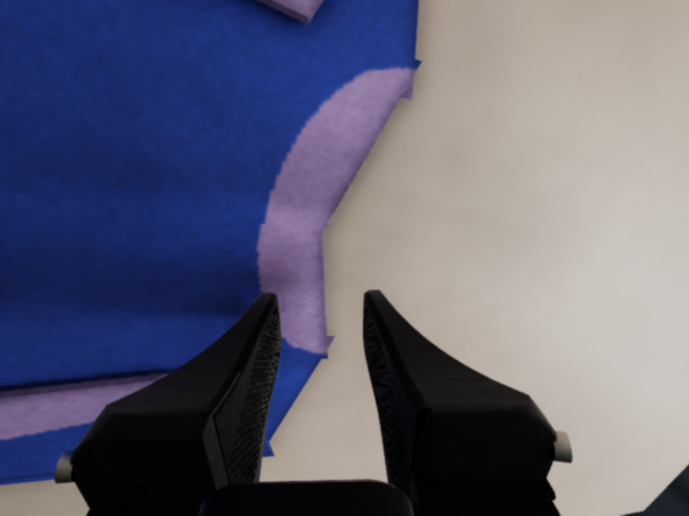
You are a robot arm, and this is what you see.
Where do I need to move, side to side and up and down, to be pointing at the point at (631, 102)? Right by 0.142 m, up by 0.072 m.
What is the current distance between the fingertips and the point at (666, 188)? About 0.206 m.
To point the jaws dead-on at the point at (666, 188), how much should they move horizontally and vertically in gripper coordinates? Right by 0.190 m, up by 0.028 m.
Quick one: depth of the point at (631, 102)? About 0.153 m.
